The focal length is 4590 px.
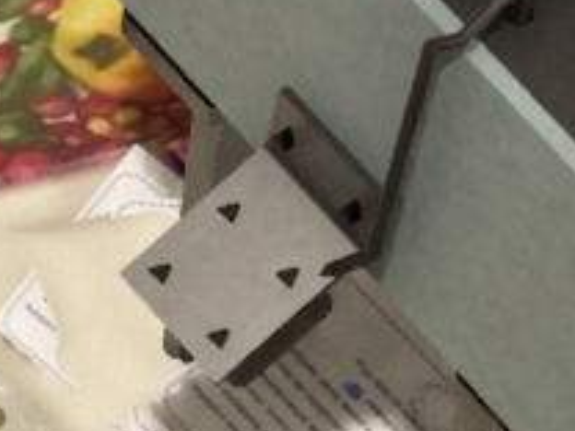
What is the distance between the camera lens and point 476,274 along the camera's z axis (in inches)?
30.33

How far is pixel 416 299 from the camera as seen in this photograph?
79.4cm

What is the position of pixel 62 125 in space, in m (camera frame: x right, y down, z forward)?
(-0.047, -0.019, 0.951)

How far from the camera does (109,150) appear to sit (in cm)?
94.8

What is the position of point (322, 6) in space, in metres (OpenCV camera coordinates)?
(0.006, -0.035, 0.764)

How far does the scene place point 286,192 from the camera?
0.798 m

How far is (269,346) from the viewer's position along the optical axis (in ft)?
2.624

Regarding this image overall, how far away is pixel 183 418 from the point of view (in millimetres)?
902

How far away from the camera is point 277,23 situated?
2.561ft

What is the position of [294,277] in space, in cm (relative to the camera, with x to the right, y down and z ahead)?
(0.1, 1.1, 79.1)

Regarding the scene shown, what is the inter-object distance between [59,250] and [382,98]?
0.172 meters

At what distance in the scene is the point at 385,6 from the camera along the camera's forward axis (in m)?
0.746

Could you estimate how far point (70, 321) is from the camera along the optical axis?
3.005 feet
